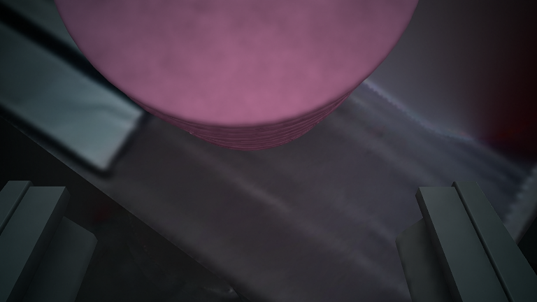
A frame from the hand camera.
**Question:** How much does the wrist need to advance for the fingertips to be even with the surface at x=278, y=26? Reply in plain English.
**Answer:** Close to 0.016 m.

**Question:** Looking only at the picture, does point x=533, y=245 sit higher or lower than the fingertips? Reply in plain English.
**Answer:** Point x=533, y=245 is lower in the picture.

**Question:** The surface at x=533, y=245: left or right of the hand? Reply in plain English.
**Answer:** Looks like right.

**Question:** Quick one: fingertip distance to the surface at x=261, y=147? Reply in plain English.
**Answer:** I'd put it at 0.052 m.

